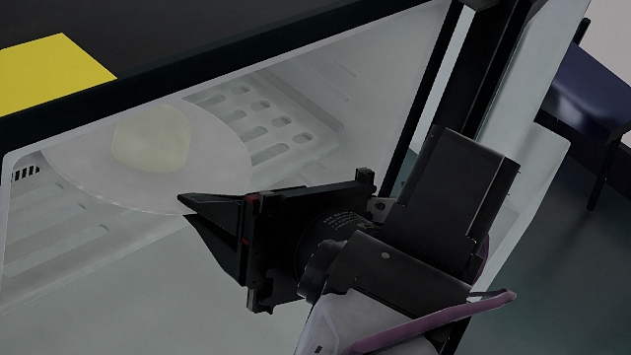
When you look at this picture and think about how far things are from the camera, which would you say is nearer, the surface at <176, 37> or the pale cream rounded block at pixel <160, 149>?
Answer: The surface at <176, 37>
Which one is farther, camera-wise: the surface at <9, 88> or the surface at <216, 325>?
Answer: The surface at <216, 325>
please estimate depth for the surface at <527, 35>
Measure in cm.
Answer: 80.2 centimeters
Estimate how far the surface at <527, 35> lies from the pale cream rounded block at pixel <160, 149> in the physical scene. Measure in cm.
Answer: 29.9 centimeters
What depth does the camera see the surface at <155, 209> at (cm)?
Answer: 68.3 centimeters
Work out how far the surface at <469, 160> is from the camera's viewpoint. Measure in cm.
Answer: 56.0 centimeters
